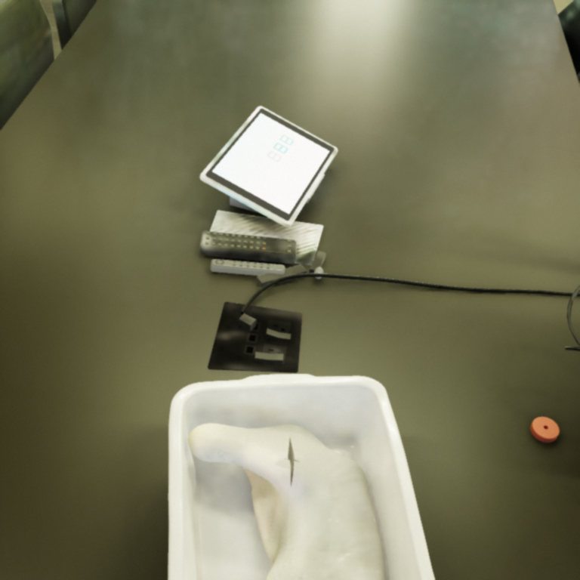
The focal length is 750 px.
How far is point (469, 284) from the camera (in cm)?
123.7
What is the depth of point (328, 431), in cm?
97.7
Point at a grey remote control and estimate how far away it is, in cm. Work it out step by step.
Pixel: (250, 270)
Endpoints: (210, 265), (284, 271)
Apparent size = √((284 − 210)² + (271 − 265)²) = 74 px
Real size ≈ 11.9 cm
Distance = focal length × real size / apparent size = 750 × 11.9 / 74 = 120.6 cm
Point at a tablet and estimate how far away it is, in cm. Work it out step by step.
Pixel: (294, 160)
Endpoints: (228, 141), (314, 189)
Apparent size = √((314 − 228)² + (189 − 141)²) = 98 px
Real size ≈ 17.5 cm
Distance = focal length × real size / apparent size = 750 × 17.5 / 98 = 133.9 cm
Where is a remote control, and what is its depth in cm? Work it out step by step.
Pixel: (285, 250)
Endpoints: (200, 242), (296, 252)
Apparent size = √((296 − 200)² + (252 − 242)²) = 97 px
Real size ≈ 16.1 cm
Distance = focal length × real size / apparent size = 750 × 16.1 / 97 = 124.5 cm
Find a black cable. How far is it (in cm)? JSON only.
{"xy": [384, 280], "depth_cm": 120.9}
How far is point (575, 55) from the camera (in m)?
2.059
